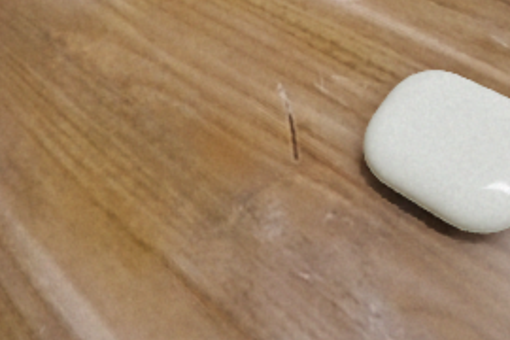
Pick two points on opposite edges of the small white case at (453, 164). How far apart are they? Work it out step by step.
Actual size ≈ 4.3 cm
Endpoints: (430, 211), (490, 90)
Apparent size = √((490 - 430)² + (211 - 90)²) = 135 px
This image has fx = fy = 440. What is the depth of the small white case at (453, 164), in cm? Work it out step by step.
Distance from the camera = focal length × actual size / apparent size = 440 × 4.3 / 135 = 14.0 cm
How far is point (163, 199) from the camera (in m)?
0.20
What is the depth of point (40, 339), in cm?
19.3
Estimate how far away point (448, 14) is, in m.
0.18
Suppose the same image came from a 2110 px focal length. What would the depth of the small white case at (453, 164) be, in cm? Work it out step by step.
Distance from the camera = focal length × actual size / apparent size = 2110 × 4.3 / 135 = 67.2 cm
